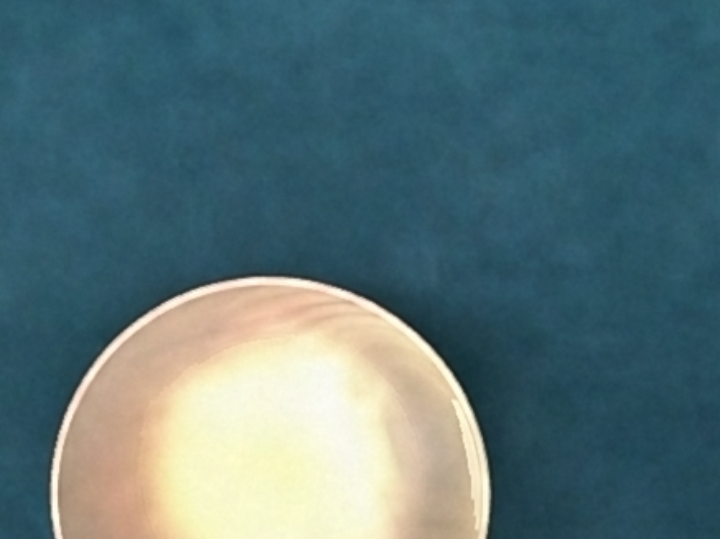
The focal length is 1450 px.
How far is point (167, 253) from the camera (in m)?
0.436
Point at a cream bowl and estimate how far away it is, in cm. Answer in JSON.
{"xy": [218, 520], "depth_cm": 43.8}
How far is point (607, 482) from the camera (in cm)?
44.4
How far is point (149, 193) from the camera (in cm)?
43.4
